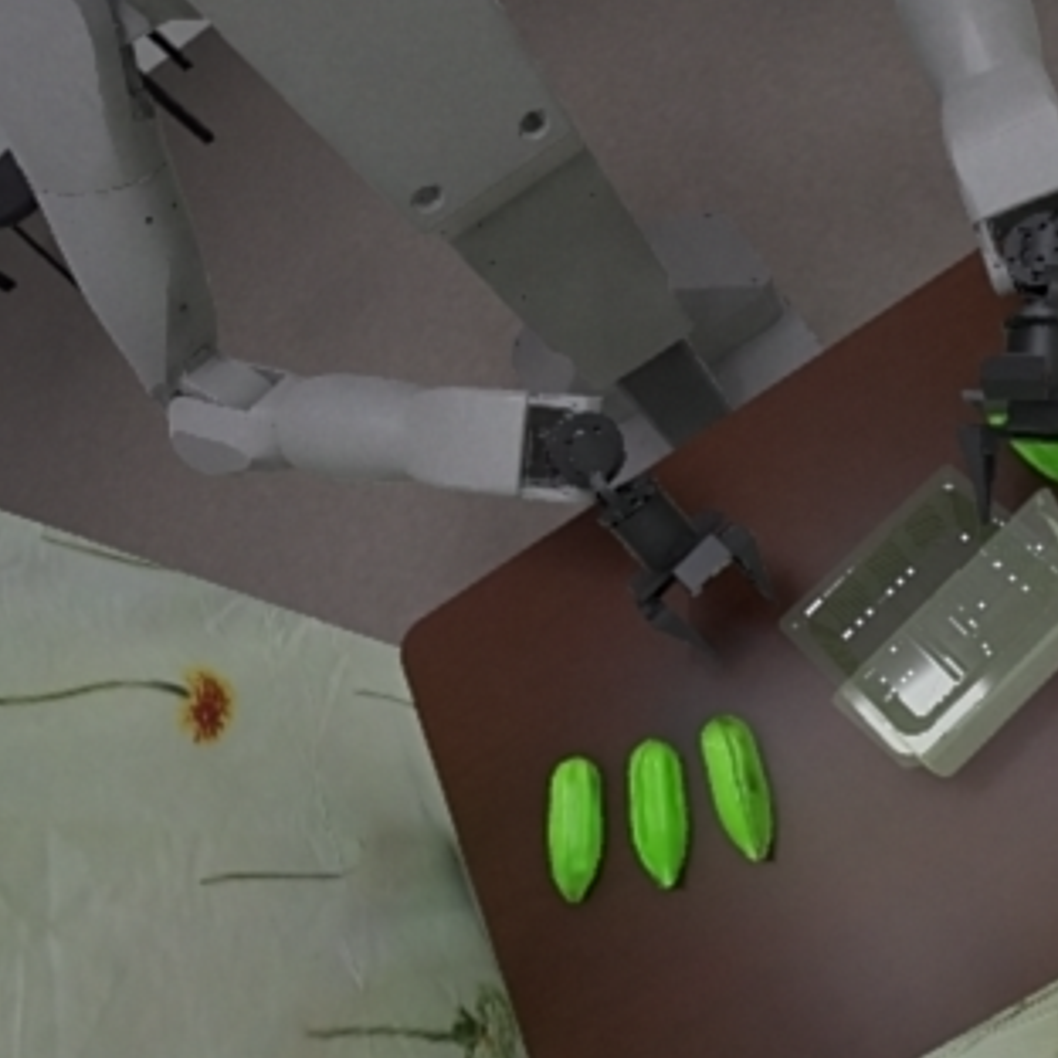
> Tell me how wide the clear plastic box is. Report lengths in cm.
It measures about 22.4 cm.
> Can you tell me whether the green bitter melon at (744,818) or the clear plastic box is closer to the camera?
Going with the clear plastic box.
